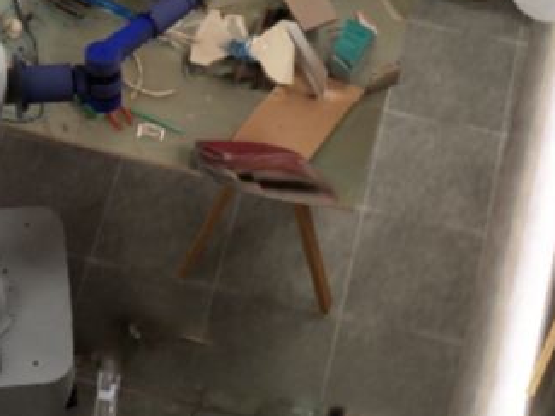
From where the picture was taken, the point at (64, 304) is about 4.97 m away.
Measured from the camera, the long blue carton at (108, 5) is 4.75 m away.
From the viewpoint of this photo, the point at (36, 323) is 4.93 m away.
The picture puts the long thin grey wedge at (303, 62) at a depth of 4.66 m.
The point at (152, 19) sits 4.22 m from the camera.
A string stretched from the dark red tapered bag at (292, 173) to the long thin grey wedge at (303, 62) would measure 0.36 m.
